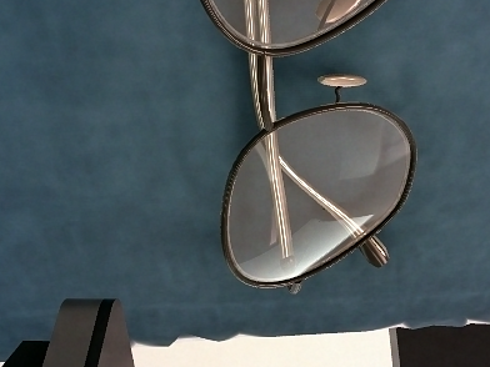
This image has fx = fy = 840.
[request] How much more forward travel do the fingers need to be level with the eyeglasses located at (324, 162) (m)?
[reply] 0.07 m
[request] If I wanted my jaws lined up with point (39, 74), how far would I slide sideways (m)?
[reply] left by 0.06 m
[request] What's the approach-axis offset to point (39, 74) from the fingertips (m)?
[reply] 0.09 m
